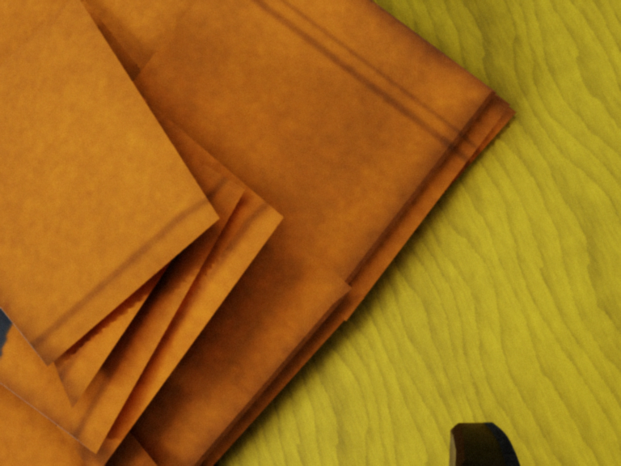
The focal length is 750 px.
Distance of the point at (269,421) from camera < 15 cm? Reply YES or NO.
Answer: NO.
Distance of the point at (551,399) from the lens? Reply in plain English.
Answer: Depth: 18.7 cm.
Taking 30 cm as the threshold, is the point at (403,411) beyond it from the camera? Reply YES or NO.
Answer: NO.
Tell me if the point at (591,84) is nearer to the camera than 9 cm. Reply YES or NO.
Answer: NO.
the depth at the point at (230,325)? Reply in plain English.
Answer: 19.7 cm or so.
